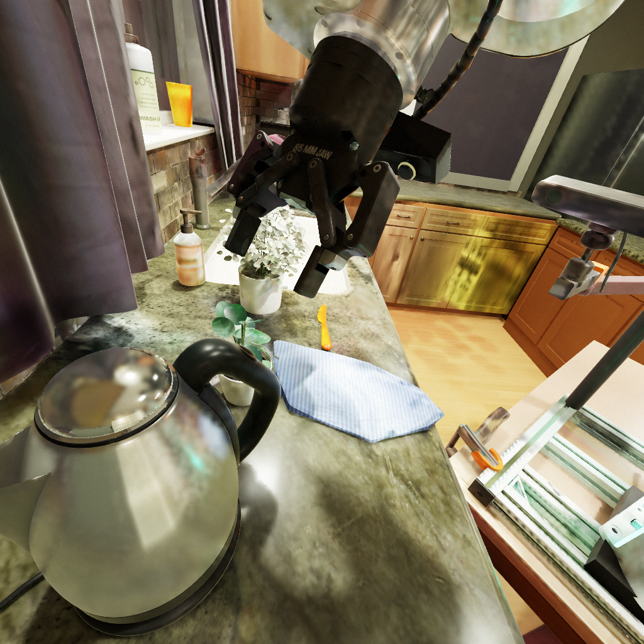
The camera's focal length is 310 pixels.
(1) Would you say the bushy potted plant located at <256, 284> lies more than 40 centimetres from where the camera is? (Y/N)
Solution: Y
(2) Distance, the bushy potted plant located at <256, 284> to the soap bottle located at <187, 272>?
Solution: 20.3 centimetres
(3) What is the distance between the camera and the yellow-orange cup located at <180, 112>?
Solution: 106.3 centimetres
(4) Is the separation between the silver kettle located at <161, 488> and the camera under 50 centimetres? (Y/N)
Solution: Y
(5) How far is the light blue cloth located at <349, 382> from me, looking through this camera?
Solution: 52.1 centimetres
